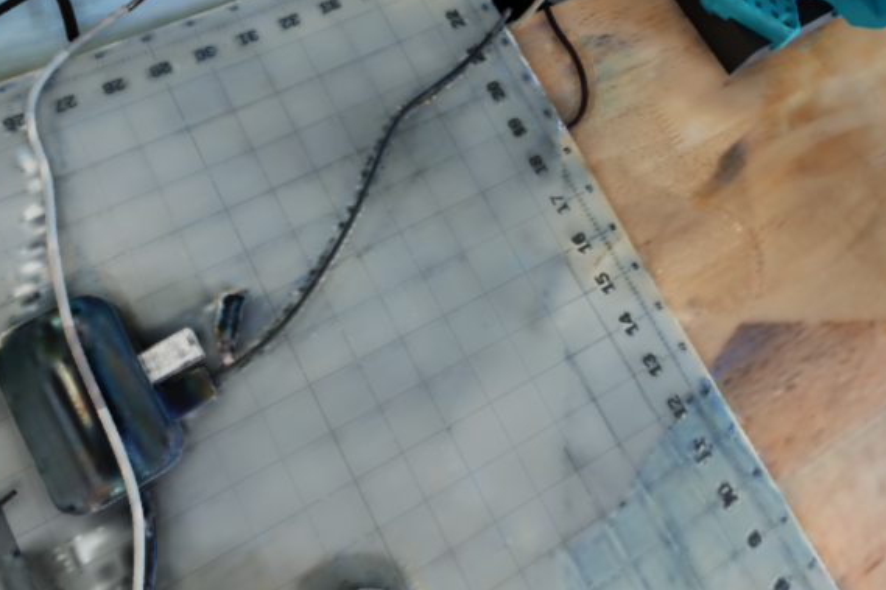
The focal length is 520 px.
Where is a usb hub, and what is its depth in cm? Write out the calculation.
Position in the image: (49, 405)
Edges: (18, 323), (91, 513)
Span in pixels = √((91 - 18)² + (513 - 323)²) = 204 px
True span ≈ 9.0 cm
Distance = focal length × true span / span in pixels = 520 × 9.0 / 204 = 22.9 cm
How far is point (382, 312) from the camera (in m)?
0.274
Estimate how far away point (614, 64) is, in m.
0.329
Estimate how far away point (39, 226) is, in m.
0.262
